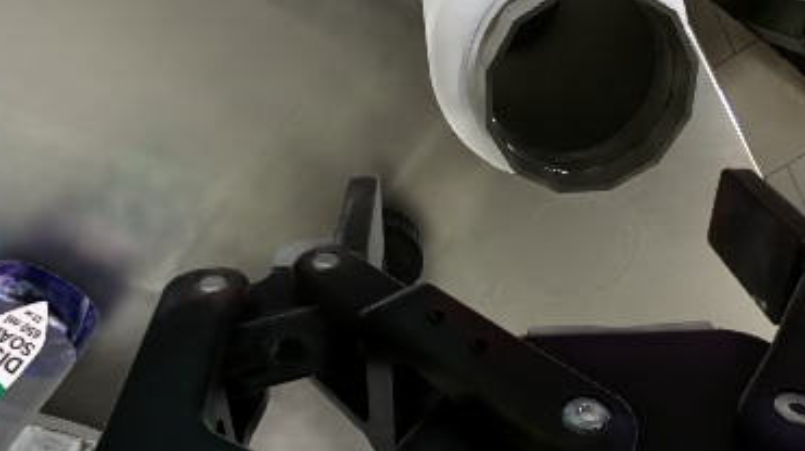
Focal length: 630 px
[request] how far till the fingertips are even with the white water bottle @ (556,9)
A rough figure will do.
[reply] Estimated 0.25 m.
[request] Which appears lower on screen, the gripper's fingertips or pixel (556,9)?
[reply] In the photo, the gripper's fingertips appear lower than pixel (556,9).
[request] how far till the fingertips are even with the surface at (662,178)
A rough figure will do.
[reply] Estimated 0.26 m.
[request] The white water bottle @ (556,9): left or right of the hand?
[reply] Right, no doubt.
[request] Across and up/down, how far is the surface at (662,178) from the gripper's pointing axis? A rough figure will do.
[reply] The sideways and vertical offset from the gripper's axis to the surface at (662,178) is 0.14 m to the right and 0.12 m down.
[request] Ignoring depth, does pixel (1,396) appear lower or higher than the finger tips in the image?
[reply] Pixel (1,396) is lower in the image.
